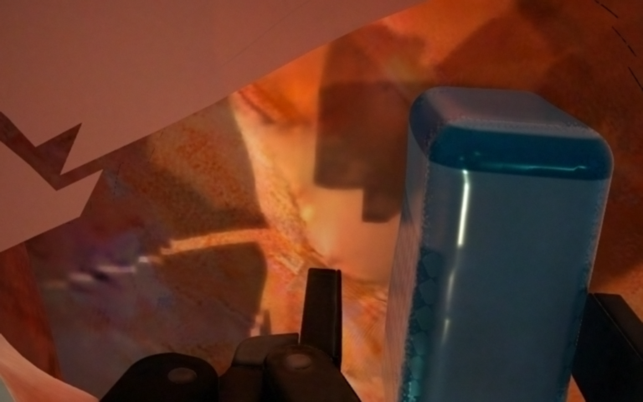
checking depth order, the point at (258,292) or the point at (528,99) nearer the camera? point at (528,99)
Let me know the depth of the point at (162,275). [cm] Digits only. 21.9
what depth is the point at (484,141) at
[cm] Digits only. 14.3
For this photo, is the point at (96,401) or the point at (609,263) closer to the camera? point at (96,401)
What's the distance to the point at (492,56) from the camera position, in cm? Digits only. 19.7
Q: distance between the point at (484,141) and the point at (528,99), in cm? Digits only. 3.9
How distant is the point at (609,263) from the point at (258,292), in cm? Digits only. 10.2
